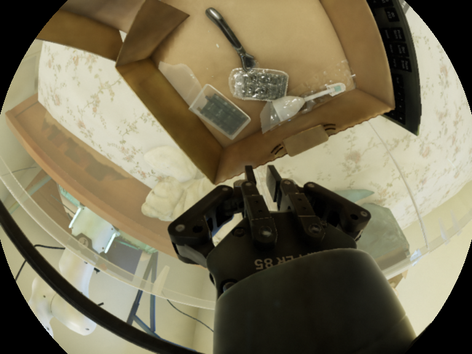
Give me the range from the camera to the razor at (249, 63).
approximately 20.4 cm
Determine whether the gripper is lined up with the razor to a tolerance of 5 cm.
no
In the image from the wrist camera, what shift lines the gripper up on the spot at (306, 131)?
right by 6.1 cm, up by 4.1 cm
